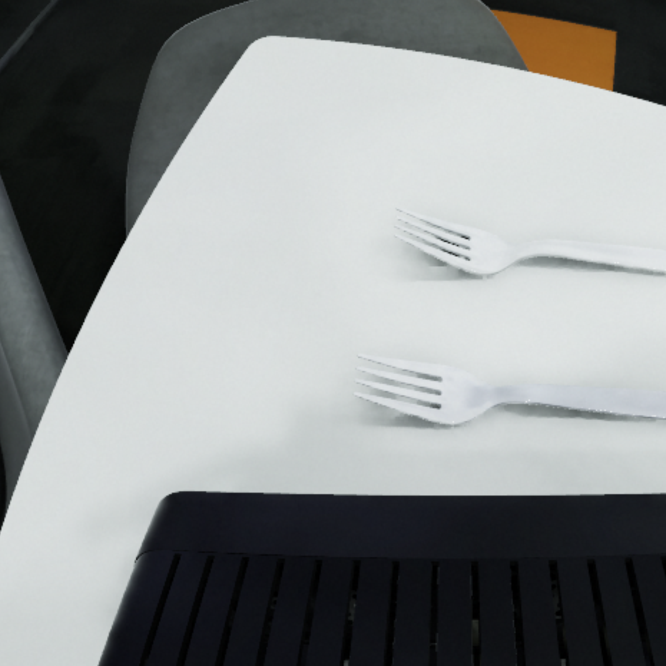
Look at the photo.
Straight-line distance, the surface at (138, 388) to the fork at (460, 406): 0.14 meters.
Straight-line distance, the surface at (63, 576) to the surface at (292, 550): 0.15 meters.
Straight-line distance, the surface at (536, 274) to the surface at (609, 278): 0.03 meters.
Straight-line distance, the surface at (307, 192) to the surface at (158, 128): 0.50 meters.
From the viewpoint of this photo, the fork at (460, 406) is 0.25 meters away.
